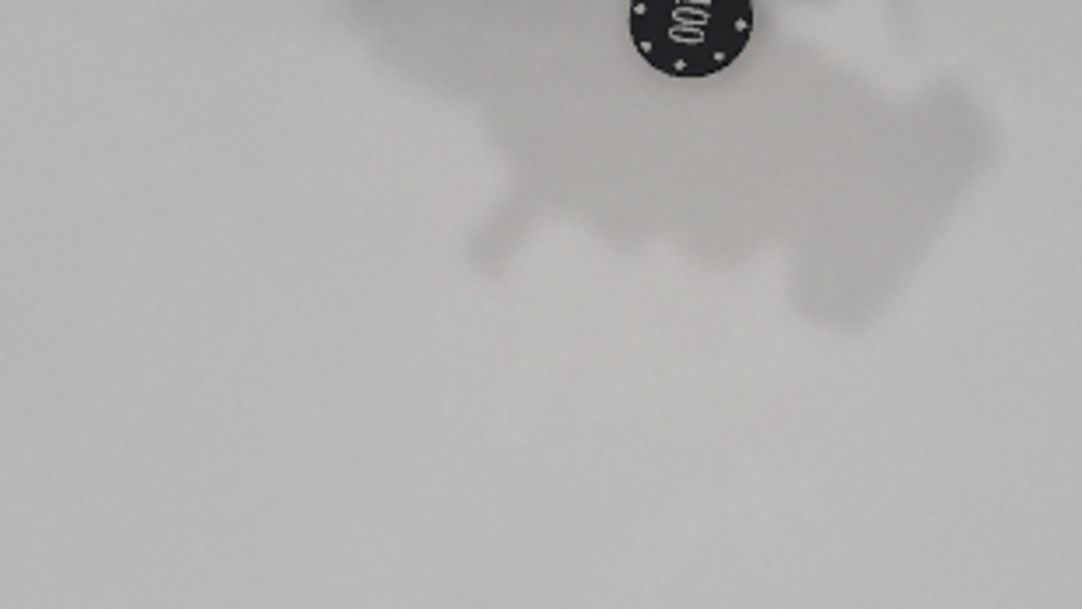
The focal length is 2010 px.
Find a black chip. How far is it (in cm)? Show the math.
Pixel: (709, 12)
Edge pixels: (631, 19), (751, 19)
Apparent size = 751 - 631 = 120 px
Real size: about 3.8 cm
Distance = focal length * real size / apparent size = 2010 * 3.8 / 120 = 63.6 cm
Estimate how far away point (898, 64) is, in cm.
61.6
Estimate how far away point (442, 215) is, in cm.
61.5
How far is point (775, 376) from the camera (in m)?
0.589
